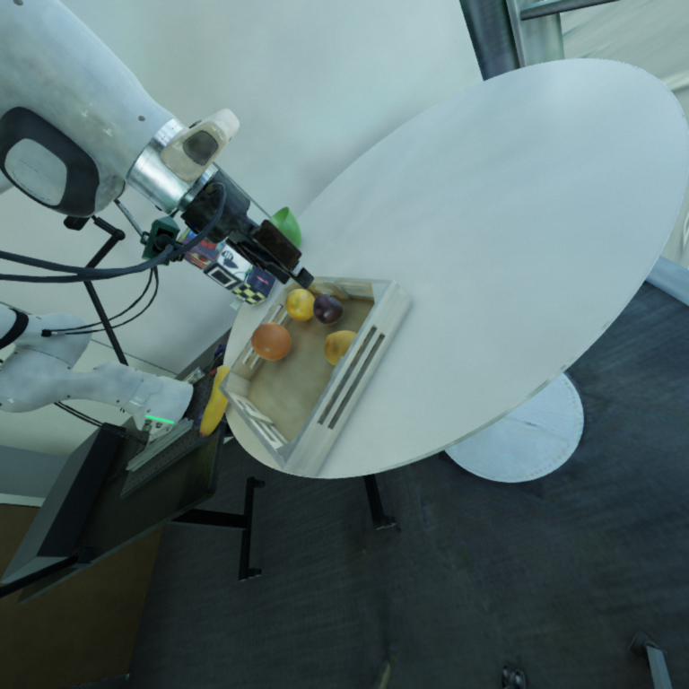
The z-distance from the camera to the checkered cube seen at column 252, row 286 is 734 mm.
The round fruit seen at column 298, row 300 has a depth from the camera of 521 mm.
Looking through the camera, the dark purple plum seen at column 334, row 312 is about 466 mm away.
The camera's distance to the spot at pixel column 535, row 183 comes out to 377 mm.
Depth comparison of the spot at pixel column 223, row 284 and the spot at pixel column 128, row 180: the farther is the spot at pixel column 223, row 284.
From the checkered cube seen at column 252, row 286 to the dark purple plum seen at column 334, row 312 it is 364 mm.
